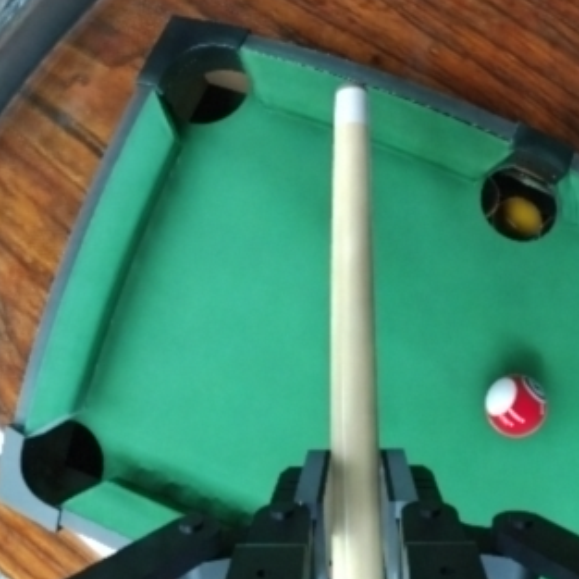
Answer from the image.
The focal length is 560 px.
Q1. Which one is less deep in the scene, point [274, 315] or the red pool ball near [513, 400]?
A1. The red pool ball near [513, 400]

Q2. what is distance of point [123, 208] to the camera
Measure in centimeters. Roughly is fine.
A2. About 23 cm

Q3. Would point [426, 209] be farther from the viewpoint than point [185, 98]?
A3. No

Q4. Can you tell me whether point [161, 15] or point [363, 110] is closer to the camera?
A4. Point [363, 110]

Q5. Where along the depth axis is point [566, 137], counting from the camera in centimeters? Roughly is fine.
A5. About 29 cm

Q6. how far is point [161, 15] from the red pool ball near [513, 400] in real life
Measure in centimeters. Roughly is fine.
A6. About 30 cm

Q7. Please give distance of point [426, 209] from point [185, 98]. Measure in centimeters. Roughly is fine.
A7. About 13 cm

